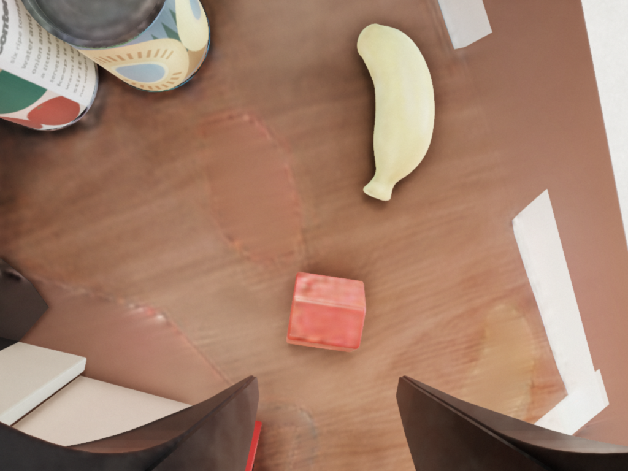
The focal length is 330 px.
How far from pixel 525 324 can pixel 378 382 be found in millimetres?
102

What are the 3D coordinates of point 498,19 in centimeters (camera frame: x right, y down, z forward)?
(10.8, -12.6, 19.4)

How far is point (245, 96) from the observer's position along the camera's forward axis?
0.195 metres

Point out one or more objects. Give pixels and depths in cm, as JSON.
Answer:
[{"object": "yellow banana", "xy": [411, 95], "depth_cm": 17.2}, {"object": "red block", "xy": [317, 299], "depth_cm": 17.1}]

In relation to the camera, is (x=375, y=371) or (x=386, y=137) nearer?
(x=386, y=137)

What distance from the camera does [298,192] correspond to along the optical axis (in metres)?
0.201

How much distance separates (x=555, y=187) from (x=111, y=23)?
0.251 metres

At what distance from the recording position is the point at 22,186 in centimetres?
19.8

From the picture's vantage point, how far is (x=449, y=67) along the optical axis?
0.642 feet

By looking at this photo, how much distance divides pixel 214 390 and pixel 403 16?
256mm

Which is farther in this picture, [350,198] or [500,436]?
[350,198]

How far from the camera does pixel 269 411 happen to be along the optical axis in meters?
0.214

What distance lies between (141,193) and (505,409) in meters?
0.269

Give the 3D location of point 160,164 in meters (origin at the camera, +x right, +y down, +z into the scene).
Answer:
(-0.092, -0.042, 0.198)

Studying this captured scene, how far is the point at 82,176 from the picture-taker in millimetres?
198

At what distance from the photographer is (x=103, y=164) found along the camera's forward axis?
197mm

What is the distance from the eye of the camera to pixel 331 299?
0.172 meters

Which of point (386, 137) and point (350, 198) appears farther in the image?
point (350, 198)
